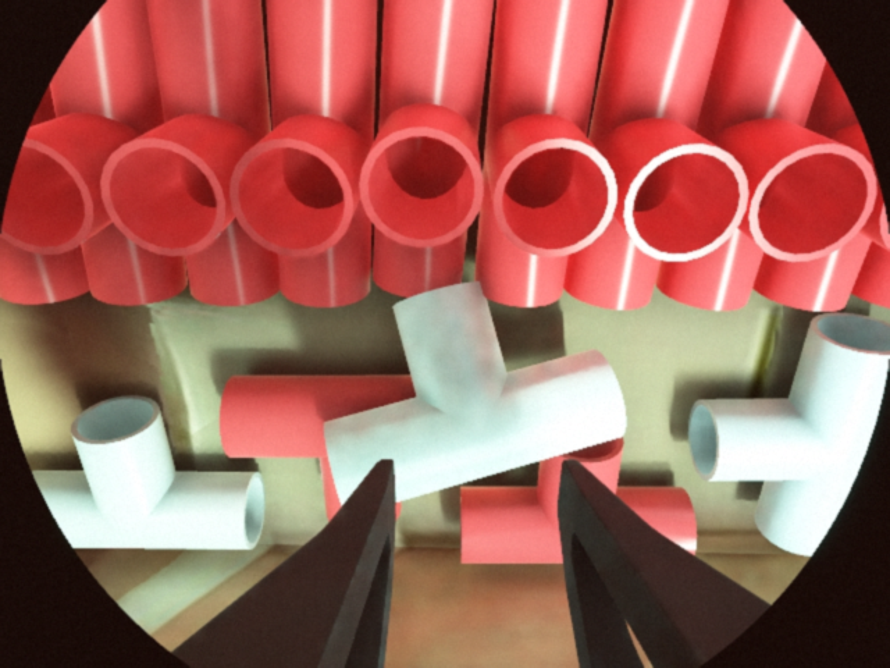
tool-frame up/down offset to the red tee at (422, 252) (cm): up by 3.5
planar TCP move to the white tee at (519, 408) (cm): right by 1.1 and up by 0.1
the spot at pixel (754, 185) distance (gripper tips) (cm): 7.9
side offset from the fingertips to the red tee at (422, 252) (cm): left by 1.2
the spot at pixel (377, 110) offset left or right of the jaws (cm): left by 2.3
the spot at pixel (600, 256) left/right from fingers (cm): right by 3.0
